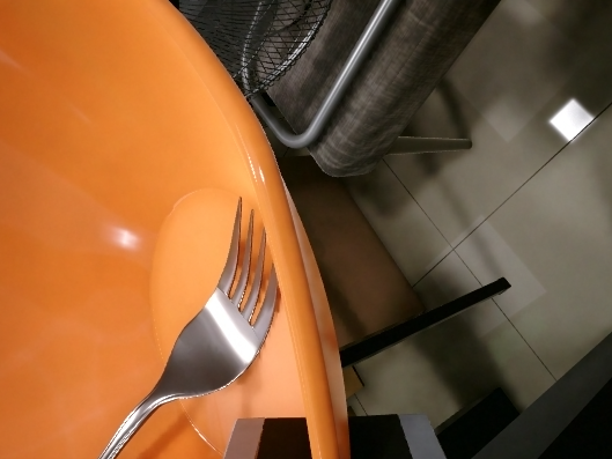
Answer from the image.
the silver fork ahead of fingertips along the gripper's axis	6.8 cm
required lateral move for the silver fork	left
